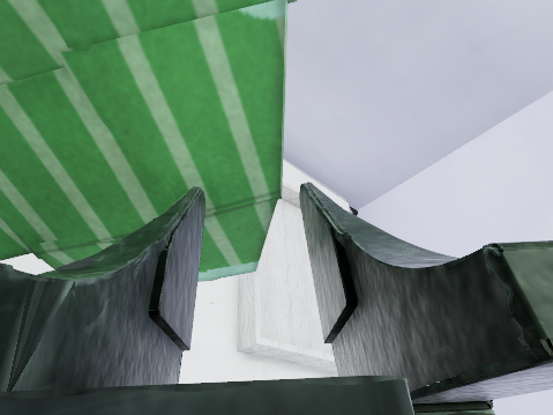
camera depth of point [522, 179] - 65.1 centimetres
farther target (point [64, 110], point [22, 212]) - Point [22, 212]
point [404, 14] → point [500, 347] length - 65.9 centimetres
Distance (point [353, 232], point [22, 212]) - 14.7 centimetres
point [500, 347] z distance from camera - 4.0 centimetres
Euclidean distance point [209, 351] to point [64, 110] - 38.9 centimetres
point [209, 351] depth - 45.9 centimetres
